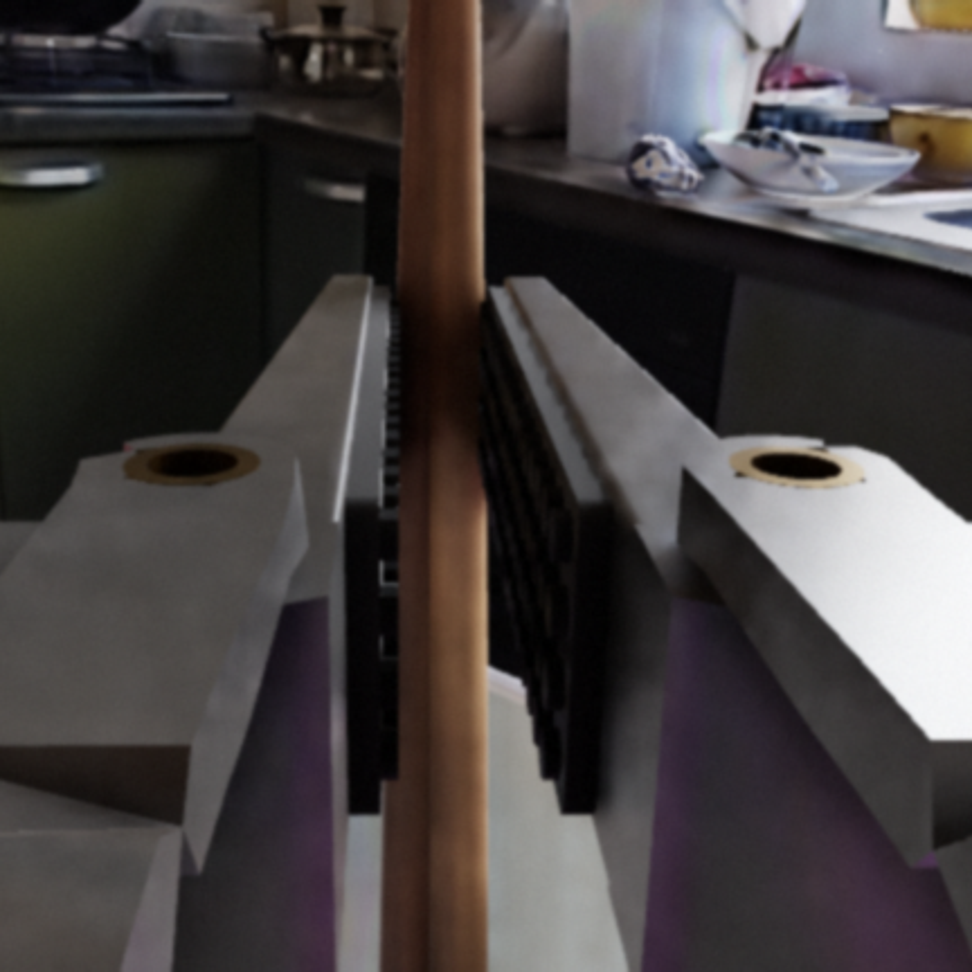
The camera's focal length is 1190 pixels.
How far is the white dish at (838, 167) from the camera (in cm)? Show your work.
Physical size: about 17.3 cm
Edge pixels: (711, 153), (895, 177)
Apparent size = sqrt((895 - 711)^2 + (177 - 153)^2) = 186 px
Depth = focal length * physical size / apparent size = 1190 * 17.3 / 186 = 110.7 cm
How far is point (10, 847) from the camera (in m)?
0.027
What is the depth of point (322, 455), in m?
0.070
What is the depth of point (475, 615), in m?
0.138
